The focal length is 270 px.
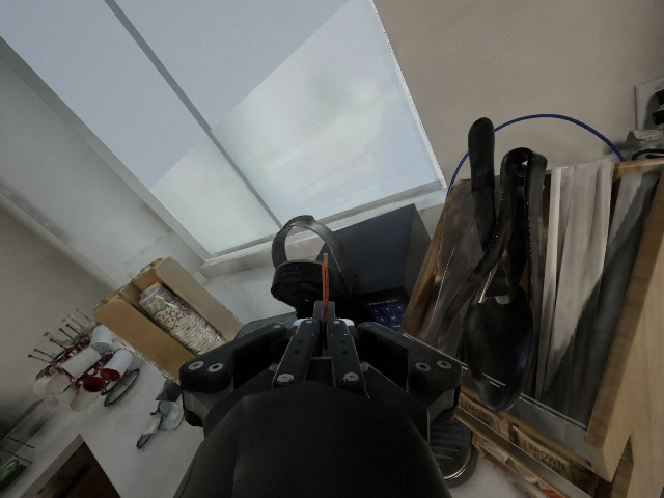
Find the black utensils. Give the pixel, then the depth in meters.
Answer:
(534, 268), 0.220 meters

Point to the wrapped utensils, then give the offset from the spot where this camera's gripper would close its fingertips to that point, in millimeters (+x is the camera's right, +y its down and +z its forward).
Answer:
(551, 396), offset (171, 63, -5)

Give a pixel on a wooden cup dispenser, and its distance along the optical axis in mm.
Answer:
[133,328], 671 mm

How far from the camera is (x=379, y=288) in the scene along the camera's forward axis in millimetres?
365

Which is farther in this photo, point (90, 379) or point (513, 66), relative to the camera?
point (90, 379)

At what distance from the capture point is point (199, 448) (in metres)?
0.076

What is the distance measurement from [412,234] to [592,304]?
0.258 metres

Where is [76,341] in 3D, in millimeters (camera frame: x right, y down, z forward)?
(-1244, 452, 1302)

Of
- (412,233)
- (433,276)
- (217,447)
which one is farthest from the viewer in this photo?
(412,233)

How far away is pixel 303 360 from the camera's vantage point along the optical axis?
0.117 meters

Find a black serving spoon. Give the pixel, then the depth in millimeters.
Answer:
(500, 340), 230 millimeters

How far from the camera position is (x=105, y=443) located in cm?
105.7

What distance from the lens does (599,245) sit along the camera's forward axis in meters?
0.199

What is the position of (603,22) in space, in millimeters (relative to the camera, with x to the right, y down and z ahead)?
(533, -445, 526)

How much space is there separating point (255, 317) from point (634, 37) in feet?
4.425

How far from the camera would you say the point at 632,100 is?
1.896 ft

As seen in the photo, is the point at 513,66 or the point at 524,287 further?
the point at 513,66

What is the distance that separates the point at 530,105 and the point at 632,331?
699mm

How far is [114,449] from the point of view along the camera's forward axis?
38.96 inches

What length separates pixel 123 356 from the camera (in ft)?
4.305

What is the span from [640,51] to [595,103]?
3.87 inches
